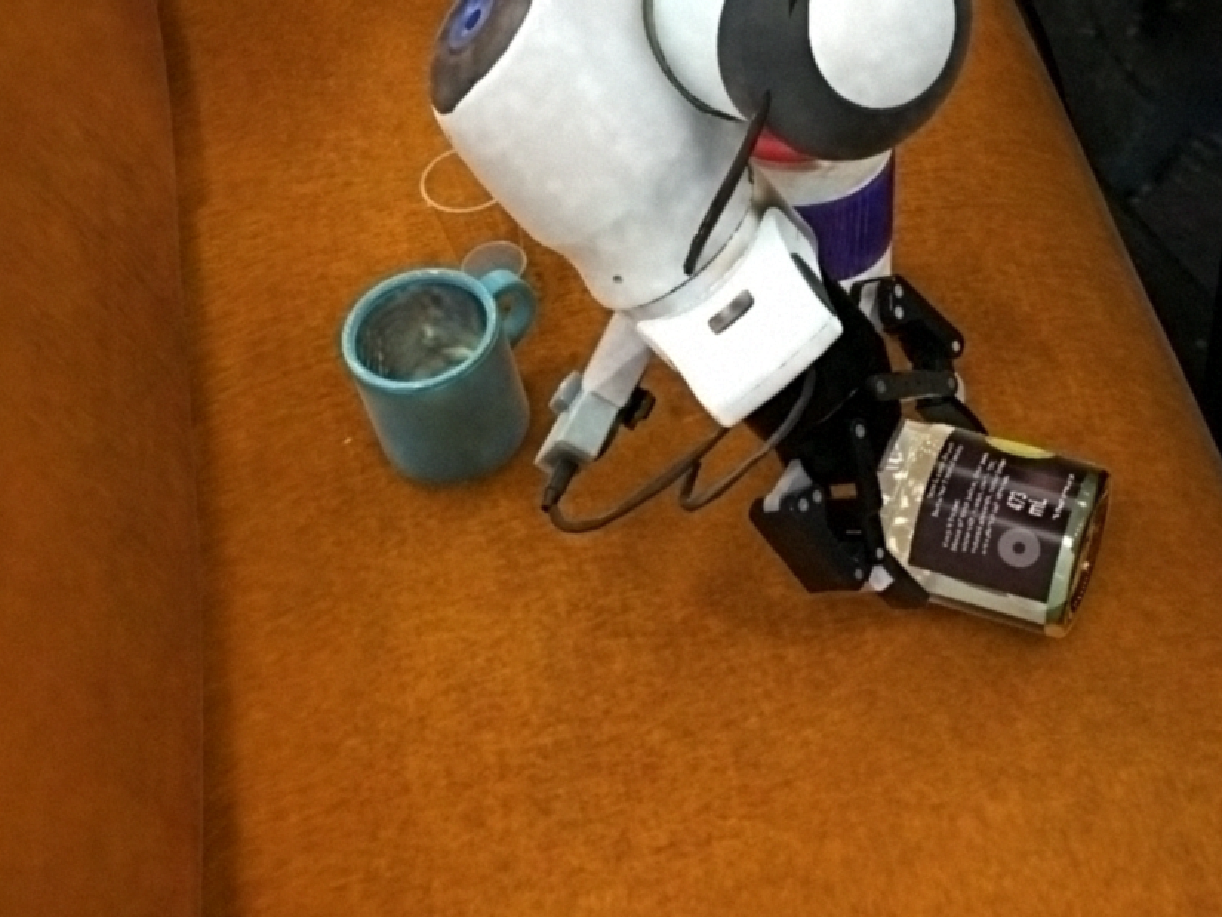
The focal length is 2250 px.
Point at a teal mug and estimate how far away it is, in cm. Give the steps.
Pixel: (446, 334)
Endpoints: (436, 484), (441, 268)
Apparent size = √((441 − 436)² + (484 − 268)²) = 216 px
Real size ≈ 11.3 cm
Distance = focal length × real size ÷ apparent size = 2250 × 11.3 ÷ 216 = 117.7 cm
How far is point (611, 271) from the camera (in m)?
0.939
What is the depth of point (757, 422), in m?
1.002
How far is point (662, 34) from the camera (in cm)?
90.8
